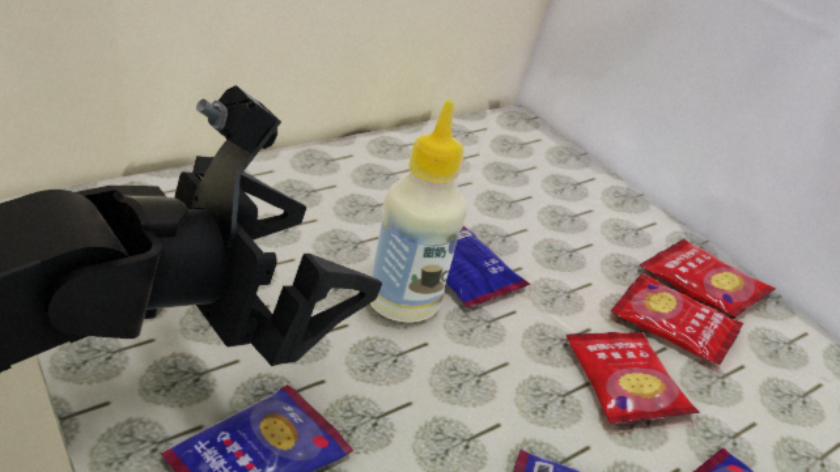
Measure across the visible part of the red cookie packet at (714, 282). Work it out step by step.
True size ≈ 9.4 cm
Edge pixels: (659, 252), (754, 304)
Apparent size = √((754 - 659)² + (304 - 252)²) = 108 px
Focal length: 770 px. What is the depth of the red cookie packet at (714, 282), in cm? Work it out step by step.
Distance from the camera = focal length · true size / apparent size = 770 · 9.4 / 108 = 67.0 cm
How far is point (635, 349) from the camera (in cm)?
59.9
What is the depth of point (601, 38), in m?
0.849
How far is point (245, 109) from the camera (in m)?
0.408
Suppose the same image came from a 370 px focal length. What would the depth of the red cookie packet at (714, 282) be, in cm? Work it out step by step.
Distance from the camera = focal length · true size / apparent size = 370 · 9.4 / 108 = 32.2 cm
